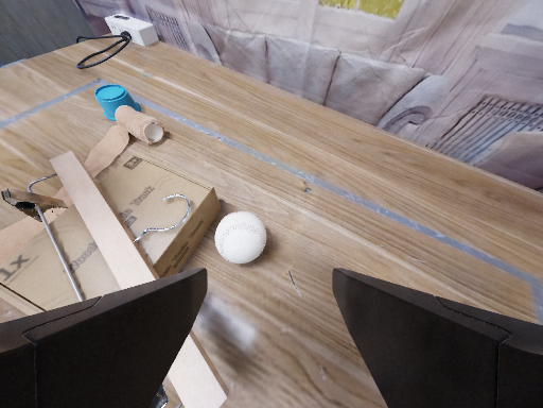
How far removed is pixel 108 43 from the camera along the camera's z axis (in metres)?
0.553

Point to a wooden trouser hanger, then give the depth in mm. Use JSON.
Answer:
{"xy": [90, 196], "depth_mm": 213}

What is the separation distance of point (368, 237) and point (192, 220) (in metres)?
0.293

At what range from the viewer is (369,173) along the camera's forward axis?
0.383m

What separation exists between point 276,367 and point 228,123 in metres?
0.461

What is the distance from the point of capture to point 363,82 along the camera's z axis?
42.4 cm

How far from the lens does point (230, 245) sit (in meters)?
0.215

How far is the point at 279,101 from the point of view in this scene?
1.587ft

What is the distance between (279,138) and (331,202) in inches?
7.71

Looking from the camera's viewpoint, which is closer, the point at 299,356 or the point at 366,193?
the point at 299,356

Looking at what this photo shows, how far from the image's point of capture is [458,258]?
0.304 m

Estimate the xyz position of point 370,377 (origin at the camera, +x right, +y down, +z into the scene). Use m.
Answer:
(0.125, 0.218, 0.216)

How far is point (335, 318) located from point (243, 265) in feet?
0.498

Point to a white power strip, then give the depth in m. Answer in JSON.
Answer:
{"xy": [120, 26], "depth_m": 0.539}

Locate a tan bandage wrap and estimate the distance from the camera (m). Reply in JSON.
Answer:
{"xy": [132, 120], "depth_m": 0.334}

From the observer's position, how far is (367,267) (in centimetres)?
28.3

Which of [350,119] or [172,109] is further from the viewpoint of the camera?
[350,119]

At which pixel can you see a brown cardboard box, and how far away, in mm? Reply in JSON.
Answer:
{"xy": [147, 185], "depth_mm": 241}

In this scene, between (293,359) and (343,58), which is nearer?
(293,359)

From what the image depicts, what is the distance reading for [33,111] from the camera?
0.382m

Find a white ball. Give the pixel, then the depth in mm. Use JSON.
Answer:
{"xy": [231, 234], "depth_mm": 215}

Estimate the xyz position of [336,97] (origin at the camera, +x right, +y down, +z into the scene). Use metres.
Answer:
(0.183, -0.298, 0.482)
